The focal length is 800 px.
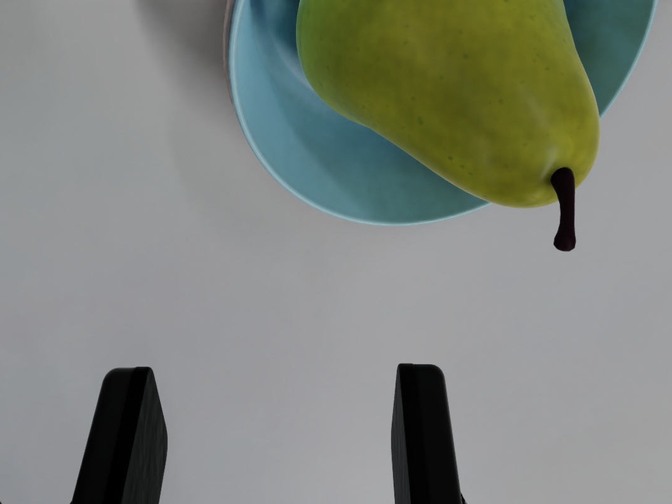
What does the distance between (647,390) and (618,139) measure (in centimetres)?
20.2

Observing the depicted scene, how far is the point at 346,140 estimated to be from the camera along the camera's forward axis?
0.256 metres

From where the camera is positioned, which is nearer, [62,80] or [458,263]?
[62,80]

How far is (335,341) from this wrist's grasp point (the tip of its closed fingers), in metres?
0.232

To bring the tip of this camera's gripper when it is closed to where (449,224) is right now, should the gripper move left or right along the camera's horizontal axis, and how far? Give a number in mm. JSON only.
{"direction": "right", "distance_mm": 56}

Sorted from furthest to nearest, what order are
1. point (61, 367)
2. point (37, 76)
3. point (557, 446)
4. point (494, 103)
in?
point (557, 446), point (61, 367), point (37, 76), point (494, 103)

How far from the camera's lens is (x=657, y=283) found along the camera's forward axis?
40.0 cm

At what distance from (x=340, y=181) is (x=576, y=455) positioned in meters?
0.327

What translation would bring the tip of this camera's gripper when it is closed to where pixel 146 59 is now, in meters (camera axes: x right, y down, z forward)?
(-0.049, -0.082, 0.118)

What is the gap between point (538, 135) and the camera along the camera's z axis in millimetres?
180

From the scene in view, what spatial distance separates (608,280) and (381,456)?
15.2 centimetres

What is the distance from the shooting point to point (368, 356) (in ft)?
1.222

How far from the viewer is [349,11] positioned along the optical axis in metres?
0.191

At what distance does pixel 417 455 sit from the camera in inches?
4.17

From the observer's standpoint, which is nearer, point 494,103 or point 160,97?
point 494,103

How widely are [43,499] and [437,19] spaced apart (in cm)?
30.3

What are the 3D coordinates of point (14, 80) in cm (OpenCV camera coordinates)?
(-9.6, -5.1, 23.7)

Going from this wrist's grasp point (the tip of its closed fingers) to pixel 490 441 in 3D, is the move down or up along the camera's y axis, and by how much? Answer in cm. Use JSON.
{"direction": "down", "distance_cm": 8.5}

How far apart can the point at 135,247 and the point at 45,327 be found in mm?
51

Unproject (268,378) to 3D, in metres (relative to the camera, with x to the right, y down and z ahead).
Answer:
(-0.031, 0.058, 0.362)

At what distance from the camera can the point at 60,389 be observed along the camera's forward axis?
32.9 centimetres

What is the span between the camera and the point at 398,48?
0.186 meters

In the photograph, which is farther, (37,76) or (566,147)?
(37,76)

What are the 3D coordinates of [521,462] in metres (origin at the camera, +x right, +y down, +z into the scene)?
(0.112, 0.127, 0.482)

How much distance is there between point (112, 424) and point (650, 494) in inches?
21.39

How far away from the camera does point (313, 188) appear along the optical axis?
23.3cm

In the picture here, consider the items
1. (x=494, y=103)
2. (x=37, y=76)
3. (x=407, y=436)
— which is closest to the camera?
(x=407, y=436)
